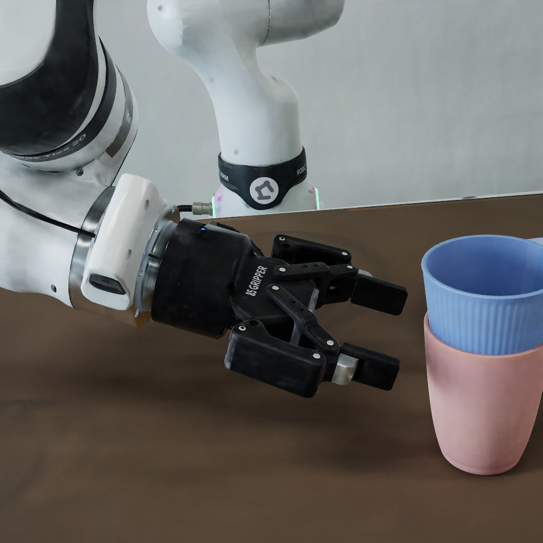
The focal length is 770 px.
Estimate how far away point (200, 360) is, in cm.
65.1
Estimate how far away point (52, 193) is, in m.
0.504
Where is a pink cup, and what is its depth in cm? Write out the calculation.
Position in the image: (470, 430)
Opposite edges: (428, 386), (535, 416)
Apparent size = sqrt((535 - 428)**2 + (416 - 386)**2) = 111 px
True size ~ 6.8 cm
Distance from the camera = focal length * true size / apparent size = 770 * 6.8 / 111 = 47.2 cm
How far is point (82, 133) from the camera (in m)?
0.472
